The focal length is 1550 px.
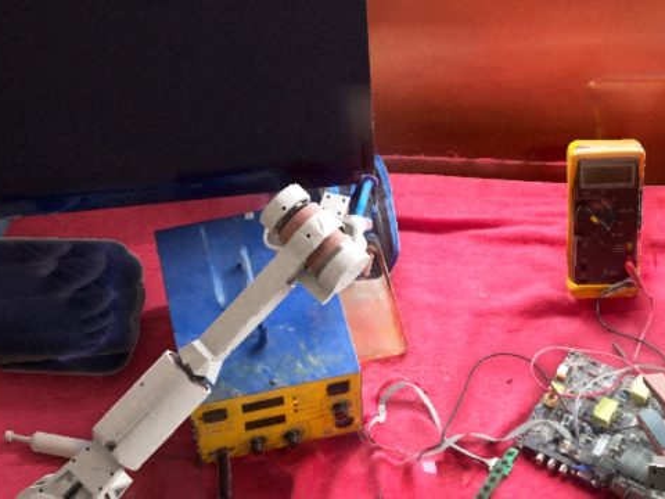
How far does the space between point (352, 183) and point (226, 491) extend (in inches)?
16.73

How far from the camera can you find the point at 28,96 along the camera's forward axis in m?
1.757

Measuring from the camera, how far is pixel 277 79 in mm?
1770

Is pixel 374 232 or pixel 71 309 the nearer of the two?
pixel 71 309

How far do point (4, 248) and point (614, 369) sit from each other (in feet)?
2.362

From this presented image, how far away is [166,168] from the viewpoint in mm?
1845

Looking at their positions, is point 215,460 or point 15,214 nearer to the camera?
point 215,460

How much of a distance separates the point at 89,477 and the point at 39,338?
16.91 inches

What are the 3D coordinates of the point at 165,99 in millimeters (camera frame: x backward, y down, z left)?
(-1776, -173, 192)

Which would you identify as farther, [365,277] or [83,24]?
[83,24]

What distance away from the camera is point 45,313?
68.48 inches

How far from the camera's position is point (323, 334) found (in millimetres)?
1666

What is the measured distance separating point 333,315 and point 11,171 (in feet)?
1.447

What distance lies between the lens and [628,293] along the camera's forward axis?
5.984 feet

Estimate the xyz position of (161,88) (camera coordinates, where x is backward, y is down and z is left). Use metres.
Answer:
(-1.764, -0.185, 0.196)

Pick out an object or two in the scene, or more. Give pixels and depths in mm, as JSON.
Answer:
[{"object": "grey ribbon cable", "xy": [384, 398], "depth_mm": 1744}, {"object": "dark padded case", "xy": [31, 305], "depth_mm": 1746}, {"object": "yellow multimeter", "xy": [595, 251], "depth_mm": 1812}, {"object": "white solder pump", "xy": [67, 447], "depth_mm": 1727}, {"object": "small green circuit board", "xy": [495, 466], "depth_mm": 1708}]

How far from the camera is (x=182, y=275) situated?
1721 millimetres

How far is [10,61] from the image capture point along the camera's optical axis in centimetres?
172.3
